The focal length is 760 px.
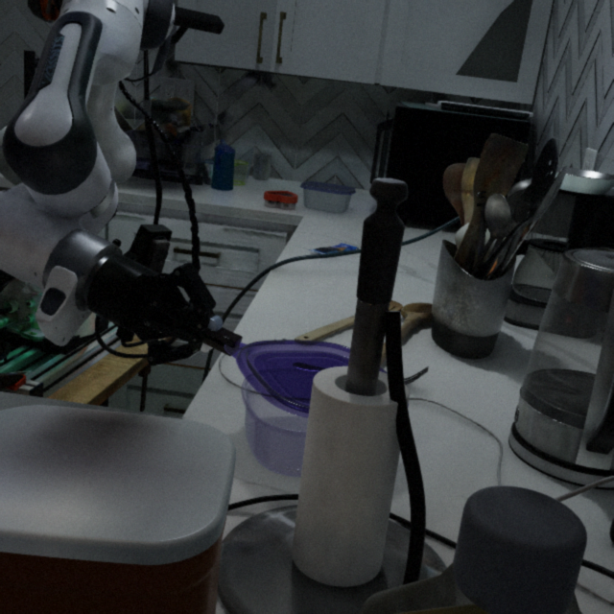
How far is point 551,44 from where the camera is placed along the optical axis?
2203mm

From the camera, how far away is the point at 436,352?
119.1cm

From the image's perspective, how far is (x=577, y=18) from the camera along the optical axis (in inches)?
76.19

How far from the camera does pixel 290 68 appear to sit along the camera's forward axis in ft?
7.698

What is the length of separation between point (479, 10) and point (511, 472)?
1789mm

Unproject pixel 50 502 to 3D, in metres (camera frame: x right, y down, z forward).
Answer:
(-0.105, 0.080, 0.311)

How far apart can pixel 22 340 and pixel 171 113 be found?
3.966 feet

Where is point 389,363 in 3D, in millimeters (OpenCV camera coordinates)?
(60, 41, 558)

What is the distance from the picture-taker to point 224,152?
237.1 cm

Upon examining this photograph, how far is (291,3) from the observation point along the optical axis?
2.292m

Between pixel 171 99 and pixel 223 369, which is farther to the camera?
pixel 171 99

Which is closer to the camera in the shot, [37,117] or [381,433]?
[381,433]

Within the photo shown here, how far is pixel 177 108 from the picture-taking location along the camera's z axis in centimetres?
239.8

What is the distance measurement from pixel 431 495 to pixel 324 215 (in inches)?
58.87

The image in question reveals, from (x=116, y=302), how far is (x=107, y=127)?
2.003 feet

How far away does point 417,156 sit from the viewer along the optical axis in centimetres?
209.2

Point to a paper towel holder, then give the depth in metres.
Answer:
(349, 521), 0.578 metres

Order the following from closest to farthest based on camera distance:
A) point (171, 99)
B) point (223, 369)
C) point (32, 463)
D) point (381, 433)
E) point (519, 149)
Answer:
point (32, 463) → point (381, 433) → point (223, 369) → point (519, 149) → point (171, 99)
